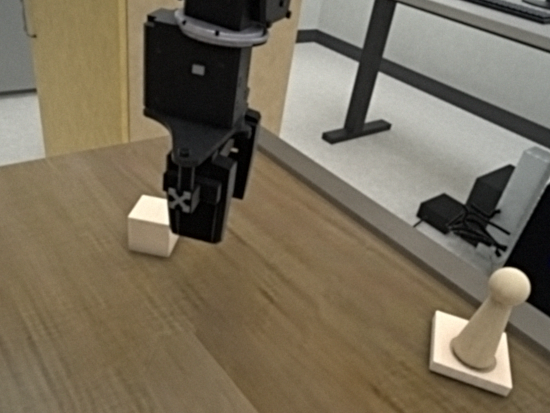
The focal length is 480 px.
**The wooden block at x=151, y=220 from the wooden pawn at x=511, y=293, distance? Give it in m. A rough figure will do. Just the number.**
0.22

**Does the wooden block at x=151, y=220 or the wooden pawn at x=511, y=293 sit farther from the camera?**
wooden block

**Looking at this photo, what's the depth of the keyboard at x=494, y=6? Give it in m. A rough figure will do. Just the number.**
1.41

**Which one is closer up, the spot at pixel x=281, y=329 or the spot at pixel x=521, y=235?**
spot at pixel x=281, y=329

